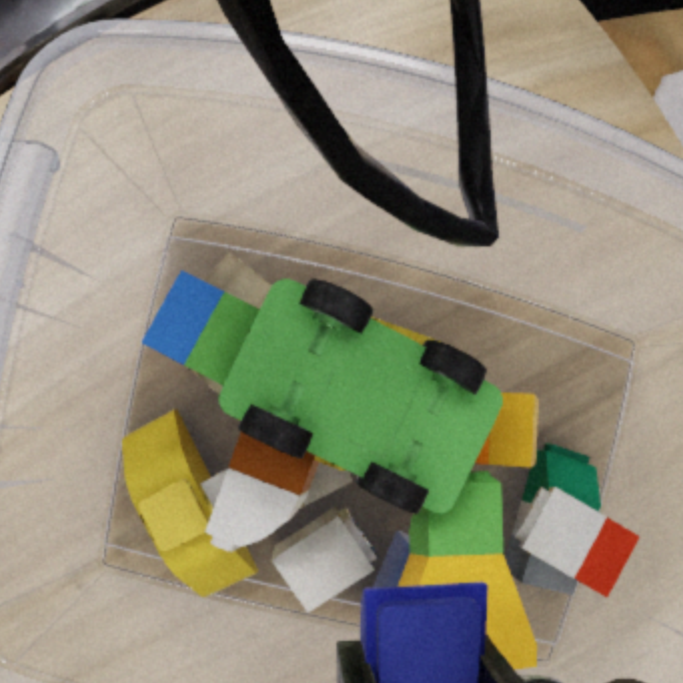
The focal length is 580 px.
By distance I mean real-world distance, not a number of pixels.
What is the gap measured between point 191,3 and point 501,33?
19.5 centimetres

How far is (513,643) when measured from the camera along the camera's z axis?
0.671ft

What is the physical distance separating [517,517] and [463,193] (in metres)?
0.252

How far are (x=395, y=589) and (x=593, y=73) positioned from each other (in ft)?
1.187

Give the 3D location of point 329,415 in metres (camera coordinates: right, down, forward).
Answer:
(-0.004, 0.026, 0.204)

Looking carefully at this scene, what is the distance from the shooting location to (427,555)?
0.214 meters

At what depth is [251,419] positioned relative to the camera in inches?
7.68

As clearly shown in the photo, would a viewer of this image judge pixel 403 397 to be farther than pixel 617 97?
No

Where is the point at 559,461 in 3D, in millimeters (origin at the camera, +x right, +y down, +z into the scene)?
(114, 57, 284)

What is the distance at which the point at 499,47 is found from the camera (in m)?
0.342

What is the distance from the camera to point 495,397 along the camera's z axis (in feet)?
0.698

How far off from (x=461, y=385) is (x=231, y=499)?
4.03 inches

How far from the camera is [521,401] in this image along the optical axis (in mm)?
245

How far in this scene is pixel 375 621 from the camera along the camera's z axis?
131 millimetres

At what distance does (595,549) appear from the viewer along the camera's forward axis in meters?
0.234
